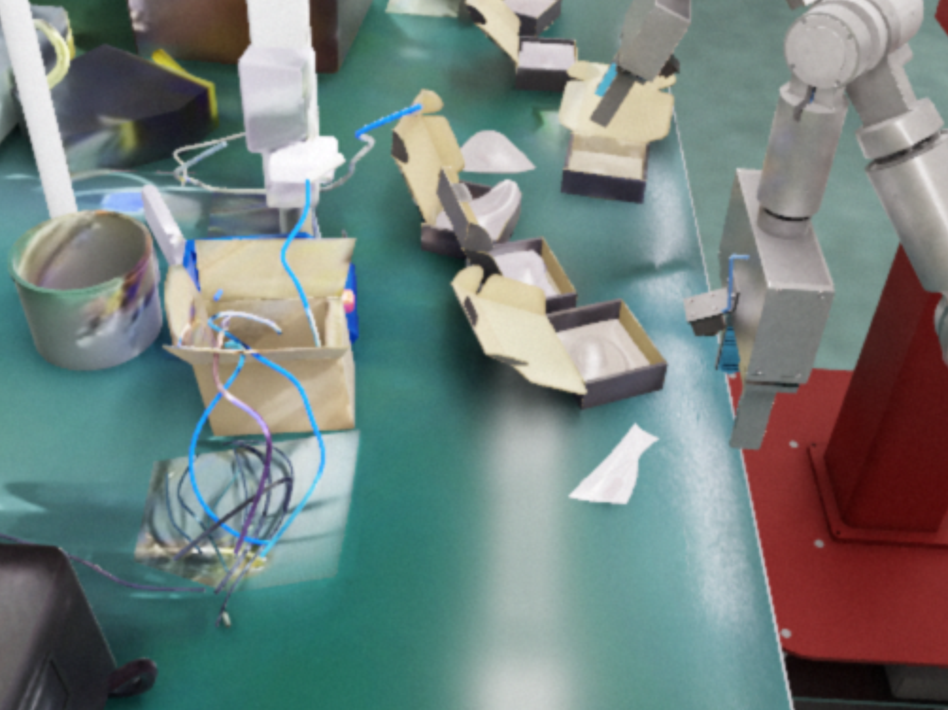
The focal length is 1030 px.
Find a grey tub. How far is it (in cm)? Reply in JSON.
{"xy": [72, 274], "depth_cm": 105.0}
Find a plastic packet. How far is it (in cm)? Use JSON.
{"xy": [612, 480], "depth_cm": 90.5}
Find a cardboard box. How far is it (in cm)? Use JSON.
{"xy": [507, 325], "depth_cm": 97.1}
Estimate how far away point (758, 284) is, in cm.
68.7
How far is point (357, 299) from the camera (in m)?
1.096
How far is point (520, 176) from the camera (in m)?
1.304
